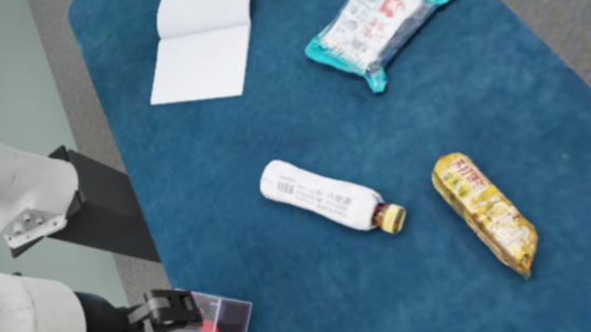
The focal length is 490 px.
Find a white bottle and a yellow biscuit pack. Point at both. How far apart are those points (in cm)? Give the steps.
White bottle: at (284, 182), depth ≈ 76.2 cm
Yellow biscuit pack: at (488, 219), depth ≈ 62.3 cm
Difference across the image ≈ 25.3 cm
Depth difference = 76.2 - 62.3 = 13.9 cm
Straight-line distance = √(difference across the image² + depth difference²) = √(25.3² + 13.9²) = 28.9 cm
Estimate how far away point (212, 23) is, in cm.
97.6
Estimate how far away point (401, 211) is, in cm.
68.8
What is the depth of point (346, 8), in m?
0.826
